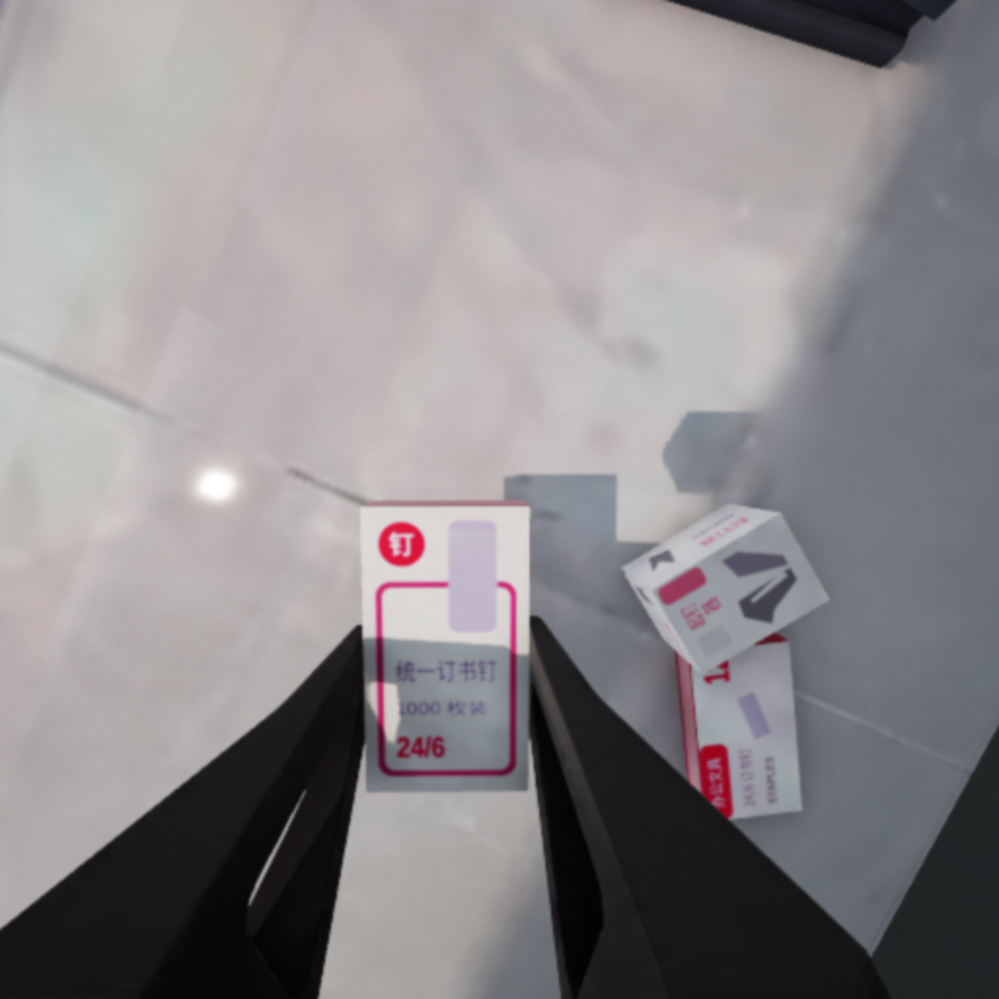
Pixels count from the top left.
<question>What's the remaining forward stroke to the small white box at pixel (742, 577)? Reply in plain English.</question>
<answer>The approach depth from the fingertips to the small white box at pixel (742, 577) is about 1.6 in.</answer>
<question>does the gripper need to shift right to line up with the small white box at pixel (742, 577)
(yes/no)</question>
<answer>Yes.</answer>
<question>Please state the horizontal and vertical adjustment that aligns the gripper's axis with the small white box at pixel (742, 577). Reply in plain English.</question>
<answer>The in-plane displacement from the gripper axis to the small white box at pixel (742, 577) amounts to 3.8 in to the right and 0.6 in down.</answer>
